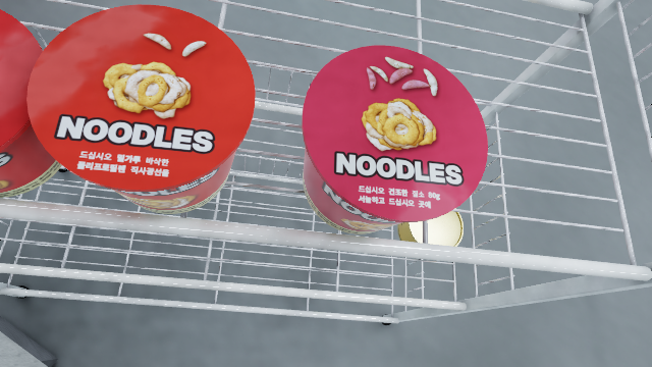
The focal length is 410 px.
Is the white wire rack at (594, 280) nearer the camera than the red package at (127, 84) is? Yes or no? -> no
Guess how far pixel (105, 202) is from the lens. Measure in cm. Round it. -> 80 centimeters
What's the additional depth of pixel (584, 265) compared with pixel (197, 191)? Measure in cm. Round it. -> 7 centimeters
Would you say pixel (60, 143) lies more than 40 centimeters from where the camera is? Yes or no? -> no
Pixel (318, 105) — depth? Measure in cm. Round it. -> 20 centimeters
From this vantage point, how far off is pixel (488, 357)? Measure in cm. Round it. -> 86 centimeters
